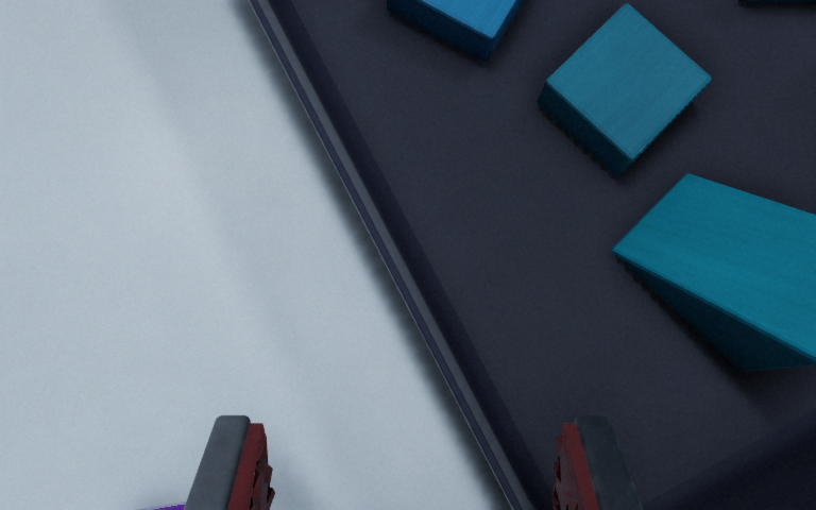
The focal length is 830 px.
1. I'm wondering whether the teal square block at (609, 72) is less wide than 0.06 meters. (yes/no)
Yes
